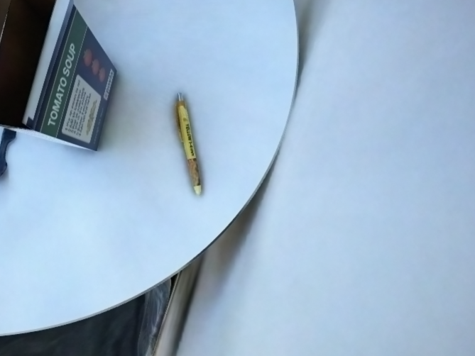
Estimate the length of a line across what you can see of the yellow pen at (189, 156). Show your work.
Real size ~ 13.5 cm
Edges: (177, 93), (197, 195)
Size in the image = sqrt((197 - 177)**2 + (195 - 93)**2) = 104 px
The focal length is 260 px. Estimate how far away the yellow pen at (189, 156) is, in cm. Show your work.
Depth = focal length * real size / size in the image = 260 * 13.5 / 104 = 33.8 cm
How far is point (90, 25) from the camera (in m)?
0.333
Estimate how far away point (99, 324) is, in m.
0.790
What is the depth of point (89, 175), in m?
0.326
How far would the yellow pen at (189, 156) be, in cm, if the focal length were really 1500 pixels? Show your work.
Depth = focal length * real size / size in the image = 1500 * 13.5 / 104 = 194.7 cm
